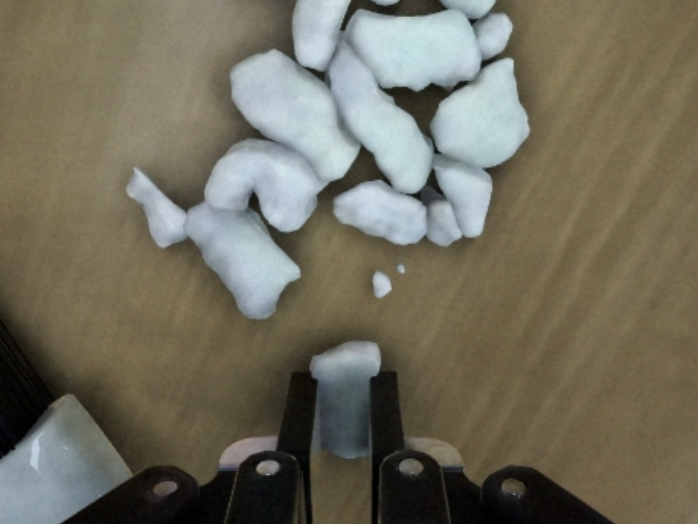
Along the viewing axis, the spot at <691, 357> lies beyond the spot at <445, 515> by 2.2 in.
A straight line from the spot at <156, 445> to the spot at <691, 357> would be 5.6 in long.
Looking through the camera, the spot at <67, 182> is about 6.1 in away.
